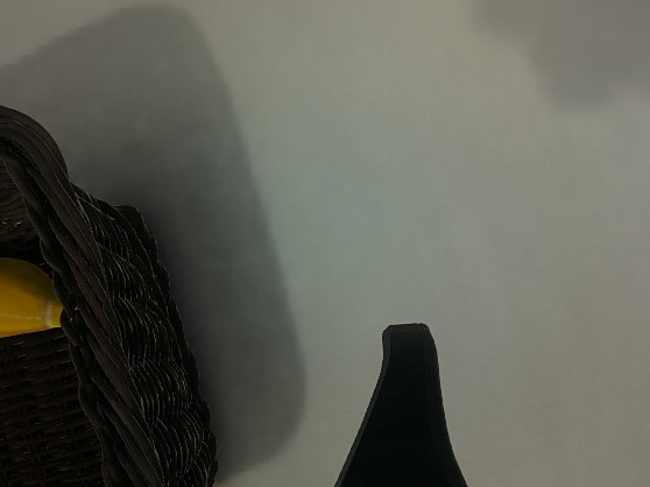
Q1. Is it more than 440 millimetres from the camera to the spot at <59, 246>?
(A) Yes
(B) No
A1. (B)

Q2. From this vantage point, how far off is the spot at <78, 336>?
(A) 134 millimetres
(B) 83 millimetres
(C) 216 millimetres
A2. (C)

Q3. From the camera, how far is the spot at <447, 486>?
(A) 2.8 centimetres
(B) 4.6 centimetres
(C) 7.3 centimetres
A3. (C)

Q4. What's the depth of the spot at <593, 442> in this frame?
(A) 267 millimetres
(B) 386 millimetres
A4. (A)

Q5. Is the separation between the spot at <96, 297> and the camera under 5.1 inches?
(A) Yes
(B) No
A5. (B)

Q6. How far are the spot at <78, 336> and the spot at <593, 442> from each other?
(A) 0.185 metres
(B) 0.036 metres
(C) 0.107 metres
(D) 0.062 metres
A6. (A)

